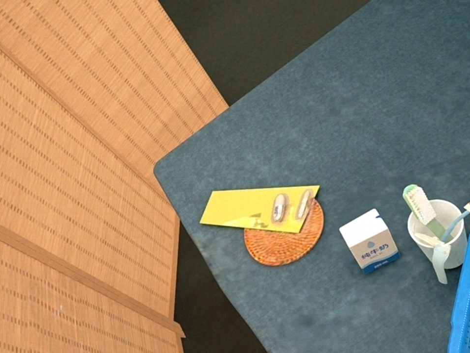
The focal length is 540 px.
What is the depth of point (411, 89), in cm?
109.0
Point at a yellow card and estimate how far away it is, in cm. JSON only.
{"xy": [255, 208], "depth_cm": 105.8}
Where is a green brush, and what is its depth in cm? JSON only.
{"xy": [421, 203], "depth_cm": 80.0}
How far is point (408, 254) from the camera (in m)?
0.902
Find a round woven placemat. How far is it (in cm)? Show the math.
Location: (263, 242)
Edge pixels: (249, 252), (323, 221)
Size in the image = √((323 − 249)² + (252 − 221)²) = 80 px
Actual size ≈ 15.0 cm
Distance = focal length × actual size / size in the image = 540 × 15.0 / 80 = 101.2 cm
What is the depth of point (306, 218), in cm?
100.6
